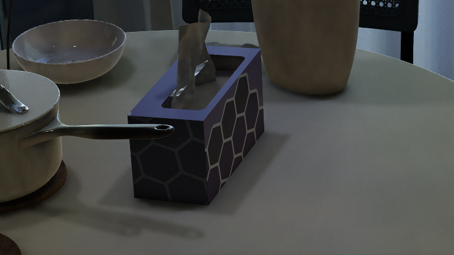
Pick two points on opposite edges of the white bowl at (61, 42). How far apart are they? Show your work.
True size ≈ 17.5 cm
Edges: (12, 51), (122, 51)
Apparent size = 122 - 12 = 110 px
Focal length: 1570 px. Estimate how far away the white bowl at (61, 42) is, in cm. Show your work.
Distance from the camera = focal length · true size / apparent size = 1570 · 17.5 / 110 = 249.8 cm
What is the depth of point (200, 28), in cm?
209.1
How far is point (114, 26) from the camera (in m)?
2.49
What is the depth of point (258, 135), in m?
2.22
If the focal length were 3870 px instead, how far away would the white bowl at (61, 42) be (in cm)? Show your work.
Distance from the camera = focal length · true size / apparent size = 3870 · 17.5 / 110 = 615.7 cm
